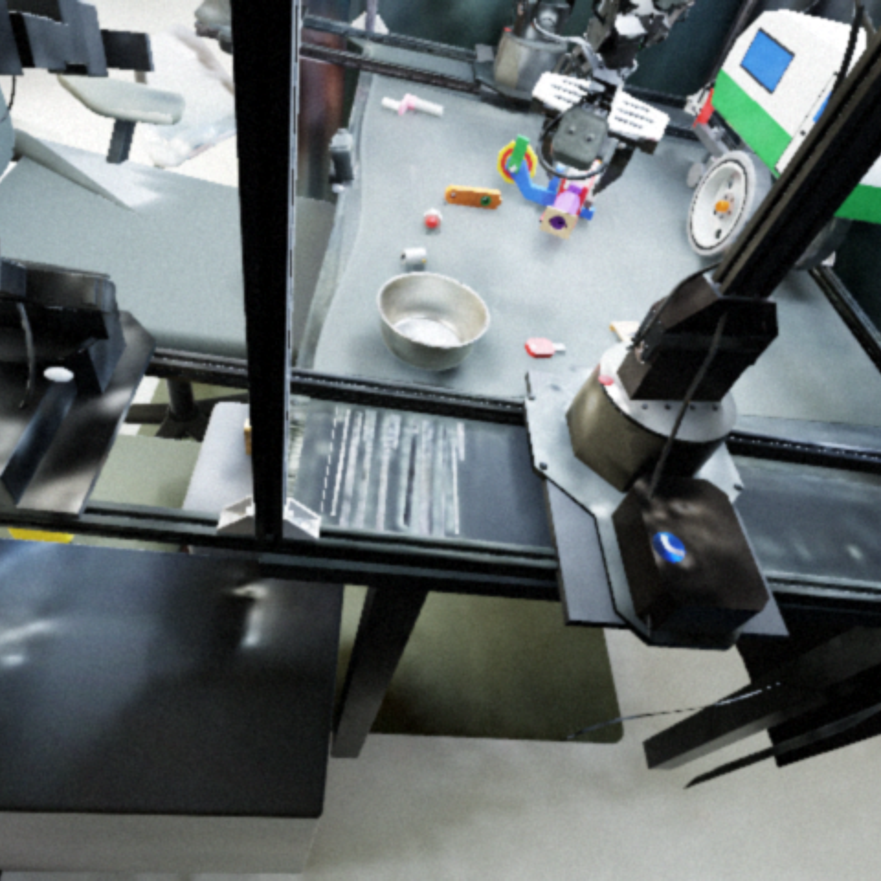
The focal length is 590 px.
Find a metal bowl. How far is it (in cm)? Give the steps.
Position in the image: (417, 311)
Opposite edges: (378, 295), (475, 343)
Size in pixels = √((475 - 378)² + (343 - 295)²) = 108 px
Actual size ≈ 11.2 cm
Depth = focal length × actual size / size in pixels = 590 × 11.2 / 108 = 61.2 cm
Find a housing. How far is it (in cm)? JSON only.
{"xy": [564, 206], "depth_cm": 78.8}
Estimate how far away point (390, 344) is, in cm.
60.2
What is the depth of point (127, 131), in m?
1.045
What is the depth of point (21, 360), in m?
0.417
